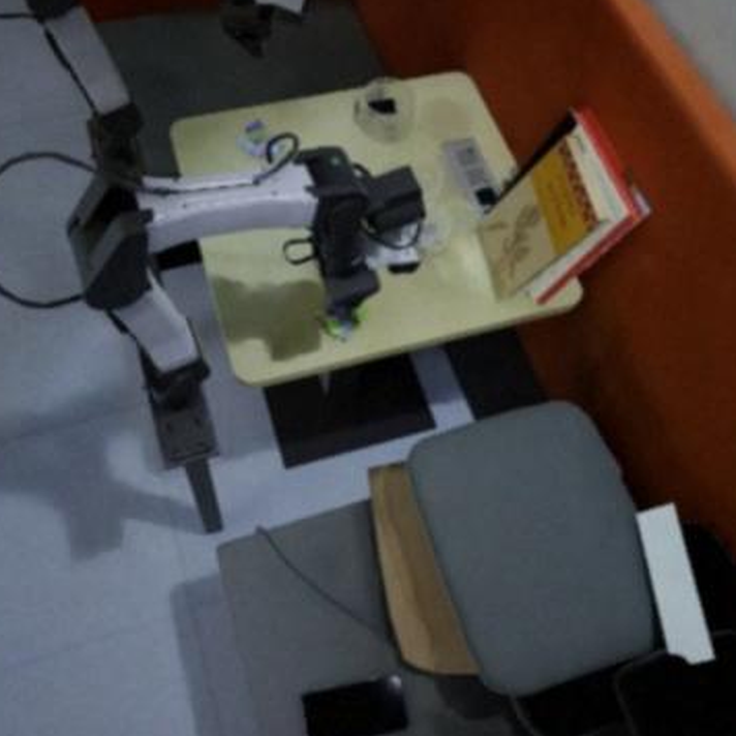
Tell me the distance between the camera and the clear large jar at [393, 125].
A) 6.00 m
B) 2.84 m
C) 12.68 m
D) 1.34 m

D) 1.34 m

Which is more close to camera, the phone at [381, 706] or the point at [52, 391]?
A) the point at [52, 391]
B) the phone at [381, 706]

B) the phone at [381, 706]

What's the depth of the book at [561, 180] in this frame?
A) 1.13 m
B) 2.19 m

A) 1.13 m

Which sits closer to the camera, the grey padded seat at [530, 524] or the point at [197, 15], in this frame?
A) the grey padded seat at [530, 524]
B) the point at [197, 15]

A) the grey padded seat at [530, 524]

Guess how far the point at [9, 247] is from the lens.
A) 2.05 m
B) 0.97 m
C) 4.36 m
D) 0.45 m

A) 2.05 m

